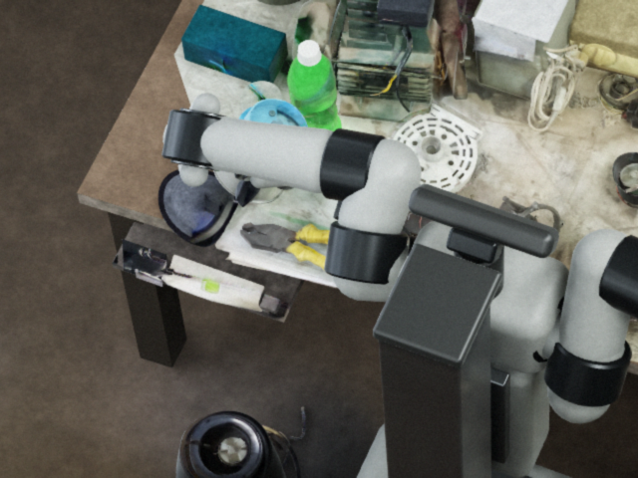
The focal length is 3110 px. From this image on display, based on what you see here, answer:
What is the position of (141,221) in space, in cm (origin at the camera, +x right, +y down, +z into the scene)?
(-25.3, -2.5, 442.5)

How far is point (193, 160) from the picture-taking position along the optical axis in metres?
3.87

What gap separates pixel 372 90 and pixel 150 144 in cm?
33.4

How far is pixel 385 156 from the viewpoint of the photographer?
3758mm

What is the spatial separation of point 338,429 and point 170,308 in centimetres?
32.4

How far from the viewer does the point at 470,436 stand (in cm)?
372.9

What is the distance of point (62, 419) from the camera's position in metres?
4.86

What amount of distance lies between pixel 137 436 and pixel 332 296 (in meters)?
0.39

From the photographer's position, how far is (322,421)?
190.47 inches

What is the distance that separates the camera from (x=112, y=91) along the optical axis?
5165mm

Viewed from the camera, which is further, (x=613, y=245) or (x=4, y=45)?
(x=4, y=45)

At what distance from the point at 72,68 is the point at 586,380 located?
1716 millimetres

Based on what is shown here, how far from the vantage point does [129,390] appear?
4883 mm

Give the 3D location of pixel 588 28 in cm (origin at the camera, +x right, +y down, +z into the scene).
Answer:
(38.0, -29.7, 437.7)

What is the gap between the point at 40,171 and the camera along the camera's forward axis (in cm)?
509.4

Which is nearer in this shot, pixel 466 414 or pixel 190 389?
pixel 466 414

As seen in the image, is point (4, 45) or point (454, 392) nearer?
point (454, 392)
